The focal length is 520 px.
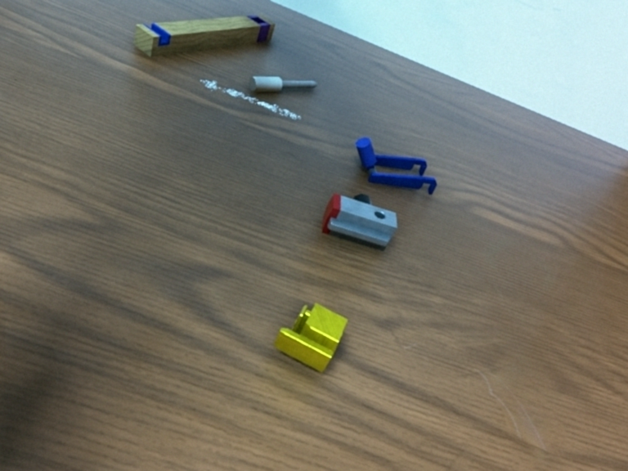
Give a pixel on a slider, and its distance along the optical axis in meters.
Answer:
[320, 334], 0.269 meters

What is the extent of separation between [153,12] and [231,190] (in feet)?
1.00

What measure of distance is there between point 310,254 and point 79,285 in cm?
14.5

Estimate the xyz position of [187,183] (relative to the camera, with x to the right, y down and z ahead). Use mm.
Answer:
(-89, -37, 362)

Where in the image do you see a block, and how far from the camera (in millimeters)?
(363,226), 365 millimeters

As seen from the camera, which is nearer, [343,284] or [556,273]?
[343,284]

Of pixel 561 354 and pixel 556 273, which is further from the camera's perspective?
pixel 556 273

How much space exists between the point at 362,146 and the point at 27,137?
0.25m

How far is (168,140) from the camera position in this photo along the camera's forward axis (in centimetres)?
39.4

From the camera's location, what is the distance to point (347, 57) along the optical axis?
66.1cm

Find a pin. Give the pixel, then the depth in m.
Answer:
(256,82), 0.492 m

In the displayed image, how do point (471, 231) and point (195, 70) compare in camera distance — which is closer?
point (471, 231)

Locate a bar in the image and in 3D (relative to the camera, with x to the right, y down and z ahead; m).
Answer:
[241,33], at (-0.079, -0.221, 0.566)

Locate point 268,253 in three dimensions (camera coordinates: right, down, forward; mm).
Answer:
(-30, 11, 337)

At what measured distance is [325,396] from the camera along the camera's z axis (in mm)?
269

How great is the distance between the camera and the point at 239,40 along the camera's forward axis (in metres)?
0.57

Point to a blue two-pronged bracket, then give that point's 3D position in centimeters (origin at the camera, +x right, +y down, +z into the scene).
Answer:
(406, 164), at (8.5, -6.5, 47.4)

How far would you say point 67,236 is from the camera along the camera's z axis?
291 mm

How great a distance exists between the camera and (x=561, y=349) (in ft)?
1.20

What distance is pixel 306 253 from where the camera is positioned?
0.35 metres

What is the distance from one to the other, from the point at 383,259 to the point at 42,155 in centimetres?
23.9

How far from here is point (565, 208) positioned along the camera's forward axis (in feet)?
1.77
